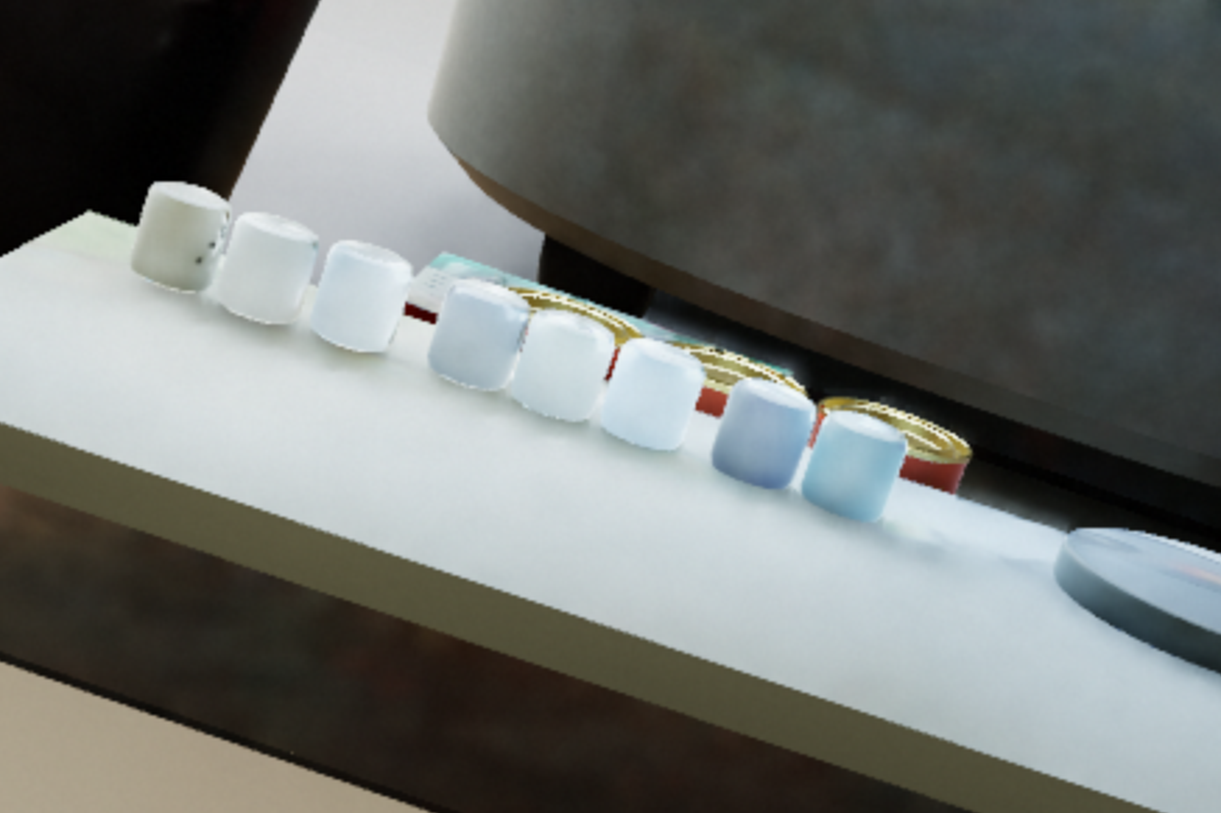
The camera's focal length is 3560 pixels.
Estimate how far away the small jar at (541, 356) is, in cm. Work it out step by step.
True size ≈ 5.5 cm
Edges: (439, 320), (603, 379)
Size in pixels = √((603 - 439)² + (379 - 320)²) = 174 px
Depth = focal length · true size / size in pixels = 3560 · 5.5 / 174 = 112.5 cm
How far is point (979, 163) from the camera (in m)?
1.382
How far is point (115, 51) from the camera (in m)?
1.294
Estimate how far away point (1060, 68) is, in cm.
137.0
